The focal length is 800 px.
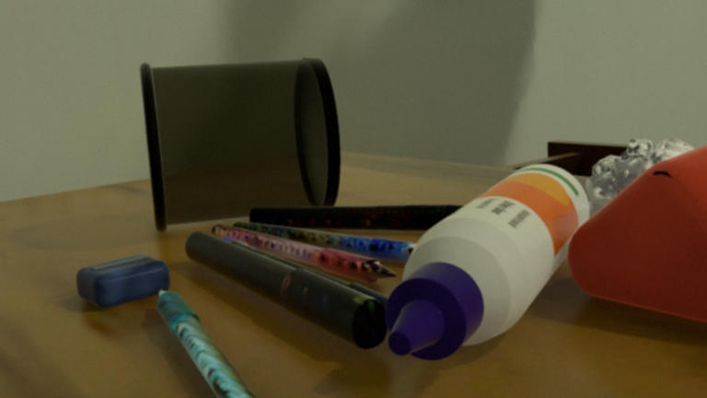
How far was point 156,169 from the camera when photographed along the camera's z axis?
378mm

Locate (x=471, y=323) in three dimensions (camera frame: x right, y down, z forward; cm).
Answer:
(3.0, 3.2, 20.1)

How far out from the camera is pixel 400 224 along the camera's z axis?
1.227 feet

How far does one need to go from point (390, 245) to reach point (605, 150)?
497 mm

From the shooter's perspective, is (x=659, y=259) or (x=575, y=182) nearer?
(x=659, y=259)

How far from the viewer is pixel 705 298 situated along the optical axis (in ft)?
0.740

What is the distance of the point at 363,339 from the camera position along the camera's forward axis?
0.229 m

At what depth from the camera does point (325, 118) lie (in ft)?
1.308

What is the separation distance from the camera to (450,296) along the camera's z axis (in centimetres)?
19.7

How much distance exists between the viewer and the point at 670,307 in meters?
0.237

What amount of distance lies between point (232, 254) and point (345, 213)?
0.091m

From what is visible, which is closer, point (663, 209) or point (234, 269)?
point (663, 209)

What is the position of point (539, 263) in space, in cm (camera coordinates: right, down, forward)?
(5.5, 1.9, 23.6)

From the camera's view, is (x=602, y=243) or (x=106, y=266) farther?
(x=106, y=266)

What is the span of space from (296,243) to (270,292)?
65 mm

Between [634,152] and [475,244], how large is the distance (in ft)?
0.505

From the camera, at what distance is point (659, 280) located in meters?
0.236
